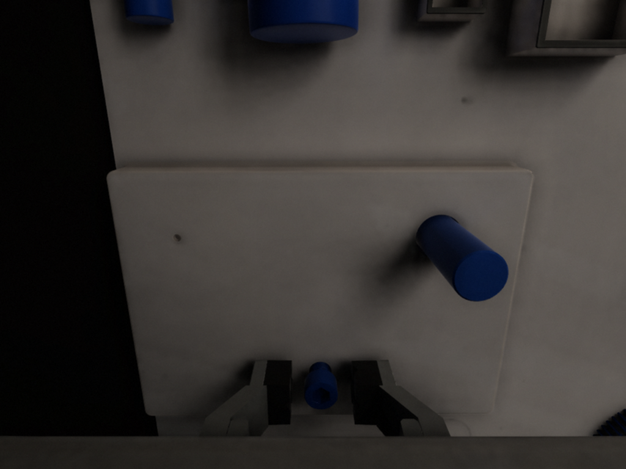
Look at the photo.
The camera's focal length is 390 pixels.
Question: Range to the small blue fastener at (317, 397) in inches?
Answer: 5.9 inches

Question: Range to the blue cylinder at (487, 276) in inches?
Answer: 4.3 inches

Question: Range to the surface at (607, 306) in inches?
Answer: 6.6 inches

Question: Range to the surface at (173, 410) in inches?
Answer: 6.5 inches

Question: Range to the surface at (64, 101) in inches?
Answer: 5.7 inches

Question: Range to the surface at (30, 135) in inches?
Answer: 5.9 inches

